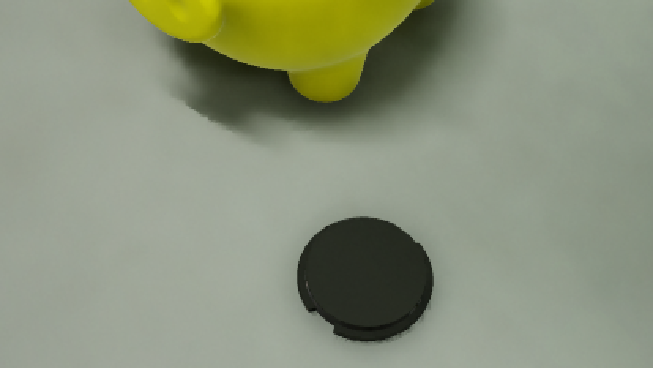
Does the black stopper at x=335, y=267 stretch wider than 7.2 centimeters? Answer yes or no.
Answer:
No
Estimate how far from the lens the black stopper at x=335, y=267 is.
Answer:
17.7 centimeters
